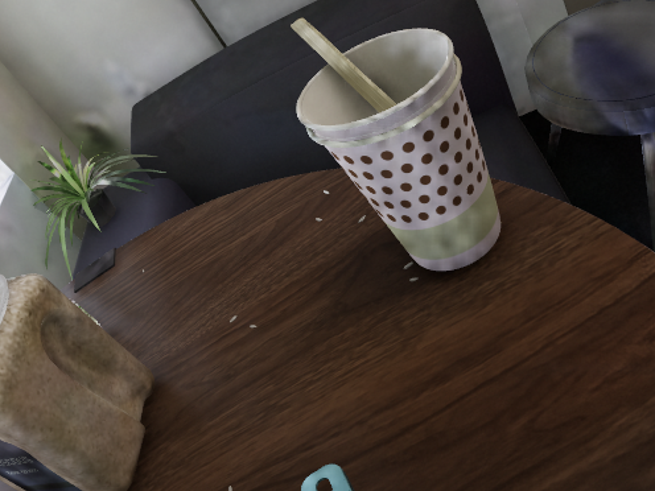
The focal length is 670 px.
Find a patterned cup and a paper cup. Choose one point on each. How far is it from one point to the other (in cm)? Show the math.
Patterned cup: pixel (440, 223), depth ≈ 35.3 cm
Paper cup: pixel (421, 64), depth ≈ 35.2 cm
Difference across the image ≈ 9.1 cm
Depth difference = 35.3 − 35.2 = 0.1 cm
Straight-line distance = √(difference across the image² + depth difference²) = √(9.1² + 0.1²) = 9.1 cm
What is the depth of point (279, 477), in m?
0.356
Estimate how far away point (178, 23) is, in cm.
169.2
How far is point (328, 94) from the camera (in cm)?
35.9
